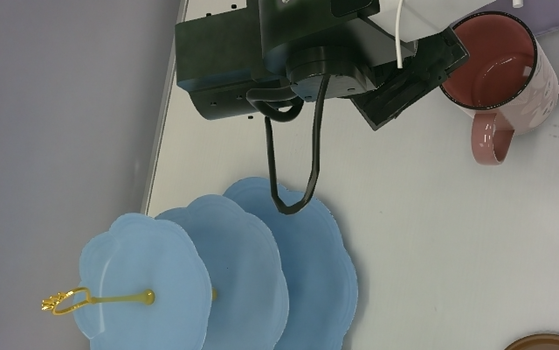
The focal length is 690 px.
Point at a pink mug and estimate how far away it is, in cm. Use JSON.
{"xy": [502, 72], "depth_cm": 69.6}
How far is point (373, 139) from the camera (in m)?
0.767
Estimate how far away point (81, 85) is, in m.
0.833
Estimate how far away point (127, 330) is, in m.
0.646
